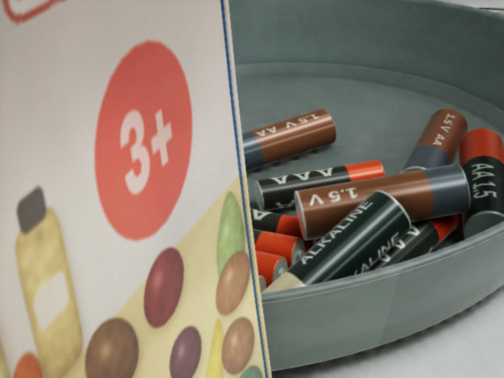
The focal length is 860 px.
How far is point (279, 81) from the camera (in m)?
0.391
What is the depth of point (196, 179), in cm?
12.6
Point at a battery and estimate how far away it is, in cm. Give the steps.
Pixel: (309, 131)
Edge pixels: (282, 120), (293, 156)
Size in the image = √((293 - 282)² + (156 - 120)²) = 38 px
Actual size ≈ 1.4 cm
Depth = focal length · actual size / size in the image = 860 · 1.4 / 38 = 31.7 cm
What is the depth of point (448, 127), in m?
0.299
